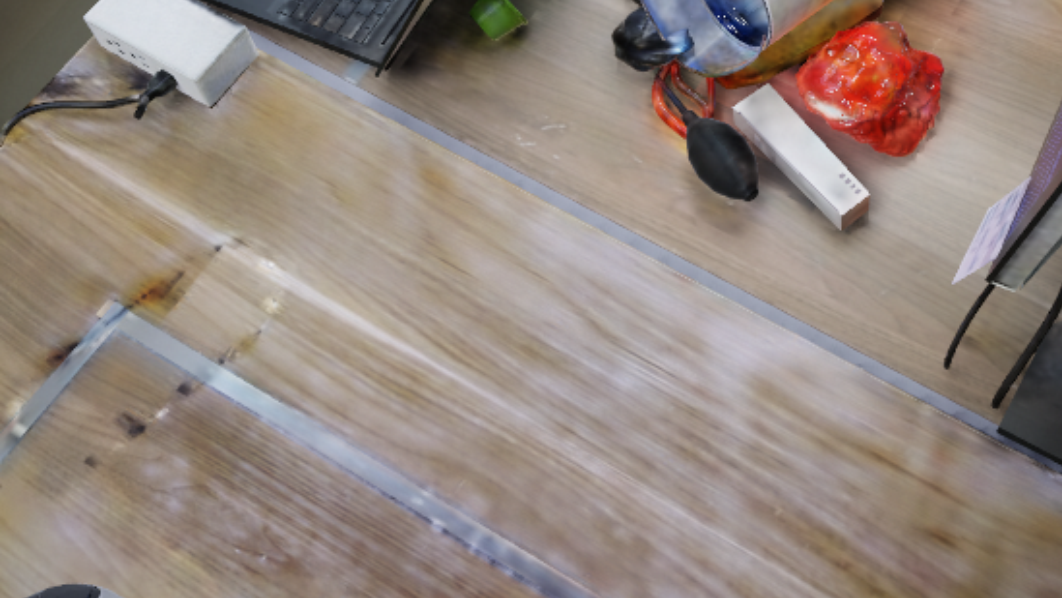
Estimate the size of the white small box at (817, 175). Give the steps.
True span ≈ 14.6 cm
Edges: (746, 98), (856, 218)
Span in pixels = √((856 - 746)² + (218 - 98)²) = 163 px
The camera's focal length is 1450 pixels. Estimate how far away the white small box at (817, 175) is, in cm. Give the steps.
Distance = focal length · true span / span in pixels = 1450 · 14.6 / 163 = 129.9 cm
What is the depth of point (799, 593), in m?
1.059
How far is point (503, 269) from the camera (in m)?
1.206
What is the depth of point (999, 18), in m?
1.342
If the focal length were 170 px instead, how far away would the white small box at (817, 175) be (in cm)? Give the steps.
Distance = focal length · true span / span in pixels = 170 · 14.6 / 163 = 15.2 cm
